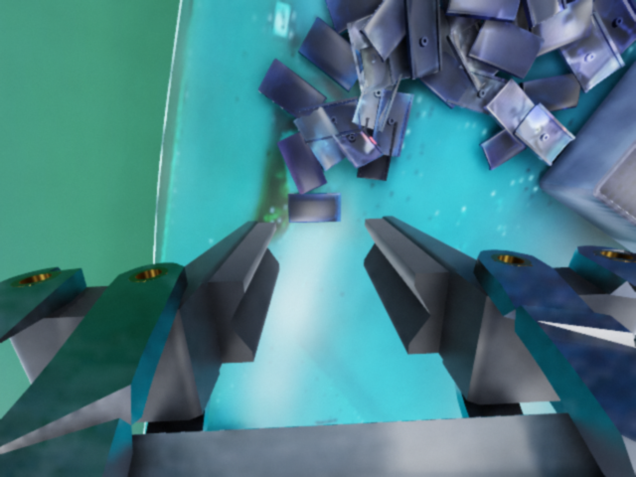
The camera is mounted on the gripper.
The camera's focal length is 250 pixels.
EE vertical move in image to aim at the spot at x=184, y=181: Up
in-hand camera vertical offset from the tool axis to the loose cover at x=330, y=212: 0.9 centimetres up
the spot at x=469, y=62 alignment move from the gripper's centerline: 6.8 centimetres right; 7.7 centimetres up
